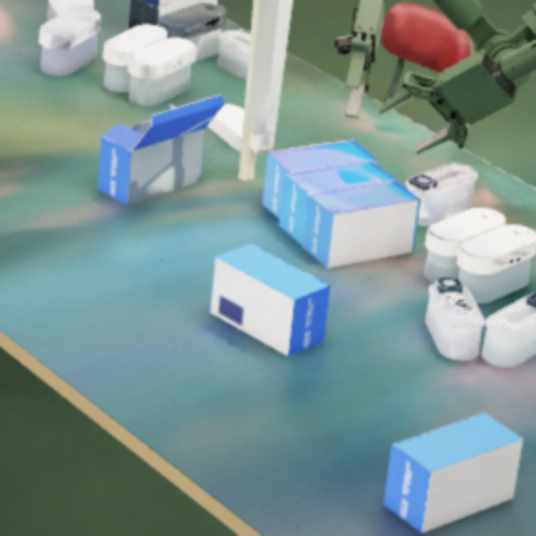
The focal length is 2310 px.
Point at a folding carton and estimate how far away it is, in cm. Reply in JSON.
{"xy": [265, 310], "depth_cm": 362.9}
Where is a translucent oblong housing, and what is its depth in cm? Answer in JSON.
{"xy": [449, 334], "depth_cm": 365.1}
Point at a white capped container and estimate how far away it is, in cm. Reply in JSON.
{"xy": [159, 86], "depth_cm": 444.0}
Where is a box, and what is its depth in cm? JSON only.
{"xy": [154, 170], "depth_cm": 406.1}
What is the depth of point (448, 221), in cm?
390.8
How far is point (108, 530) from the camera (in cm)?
448.0
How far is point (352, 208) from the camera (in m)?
3.884
